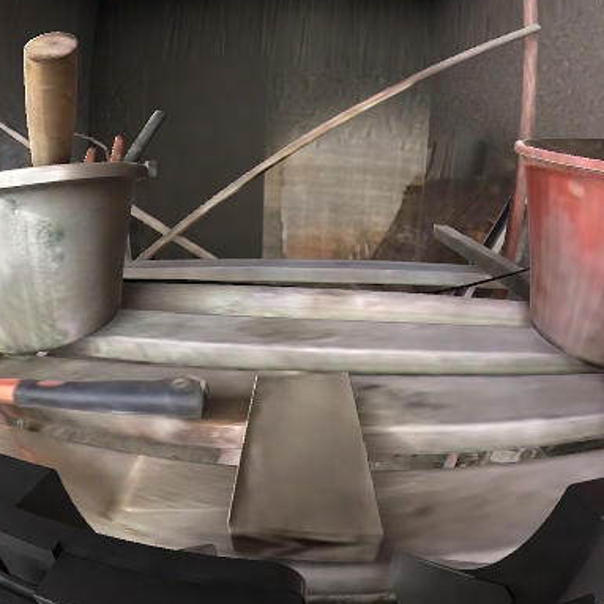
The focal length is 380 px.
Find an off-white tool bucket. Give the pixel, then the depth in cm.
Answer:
(59, 268), 26.9 cm

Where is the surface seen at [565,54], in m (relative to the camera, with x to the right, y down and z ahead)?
(1.151, -1.124, 1.137)

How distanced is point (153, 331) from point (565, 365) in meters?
0.42

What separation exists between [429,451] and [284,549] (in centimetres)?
13.6

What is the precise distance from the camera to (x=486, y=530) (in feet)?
0.49

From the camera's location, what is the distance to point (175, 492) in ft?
0.56

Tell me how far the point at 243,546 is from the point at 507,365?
11.53 inches

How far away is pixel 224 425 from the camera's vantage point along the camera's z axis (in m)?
0.23

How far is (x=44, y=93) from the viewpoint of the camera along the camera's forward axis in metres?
0.17

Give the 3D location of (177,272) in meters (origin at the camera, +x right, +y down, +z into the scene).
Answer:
(-0.286, -0.070, 0.836)

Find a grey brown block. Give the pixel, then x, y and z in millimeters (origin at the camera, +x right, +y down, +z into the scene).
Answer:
(289, 475), at (-6, 80, 162)

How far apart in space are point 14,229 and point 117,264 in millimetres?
118

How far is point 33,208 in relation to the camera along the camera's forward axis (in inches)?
9.19

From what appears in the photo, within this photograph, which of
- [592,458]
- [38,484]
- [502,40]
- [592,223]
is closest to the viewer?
[38,484]

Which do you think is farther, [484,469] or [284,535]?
[484,469]

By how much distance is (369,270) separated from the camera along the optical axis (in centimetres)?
82.8

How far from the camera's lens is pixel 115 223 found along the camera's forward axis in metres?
0.31

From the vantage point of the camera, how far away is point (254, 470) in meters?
0.16

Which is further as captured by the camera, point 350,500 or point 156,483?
point 156,483
